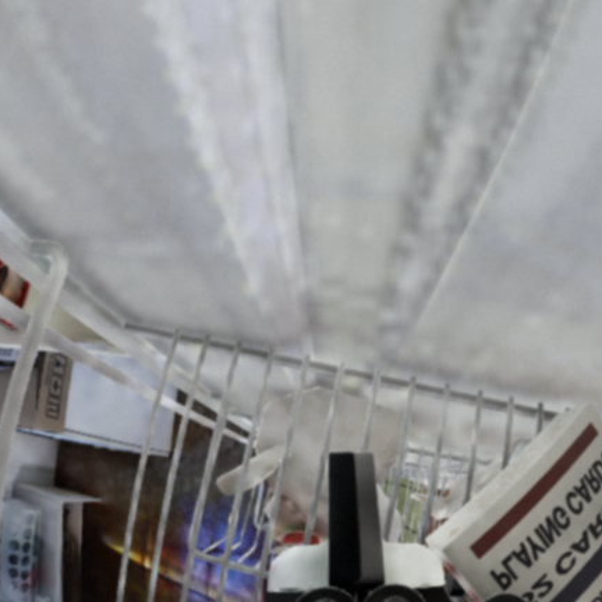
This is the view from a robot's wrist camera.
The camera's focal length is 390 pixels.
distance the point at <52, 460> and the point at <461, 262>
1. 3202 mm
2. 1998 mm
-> 2
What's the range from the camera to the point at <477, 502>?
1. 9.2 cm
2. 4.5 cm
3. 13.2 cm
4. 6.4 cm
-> 1
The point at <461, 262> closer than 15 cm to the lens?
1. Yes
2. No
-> 1
